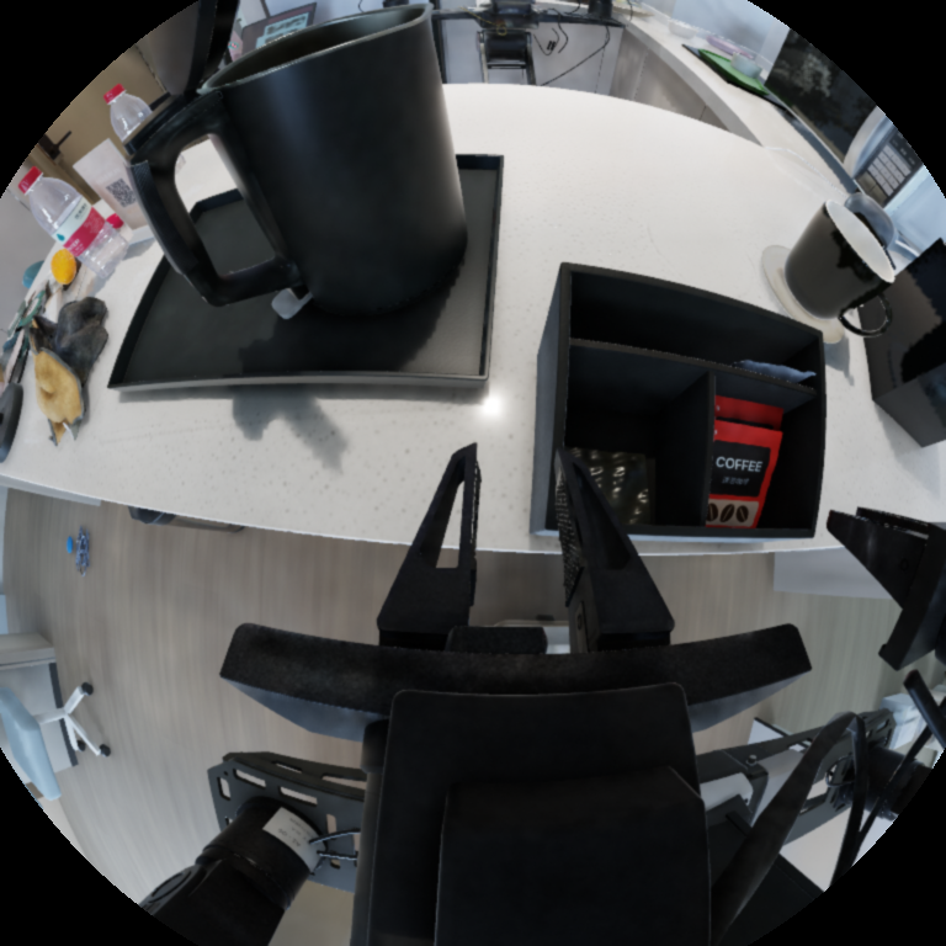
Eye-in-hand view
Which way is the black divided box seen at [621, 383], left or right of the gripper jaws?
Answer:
right
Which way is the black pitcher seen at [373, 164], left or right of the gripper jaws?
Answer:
left
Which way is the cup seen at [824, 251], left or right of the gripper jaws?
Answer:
right
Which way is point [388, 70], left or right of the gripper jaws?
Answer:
left
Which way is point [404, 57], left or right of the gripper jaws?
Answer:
left
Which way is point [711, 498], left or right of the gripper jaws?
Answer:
right
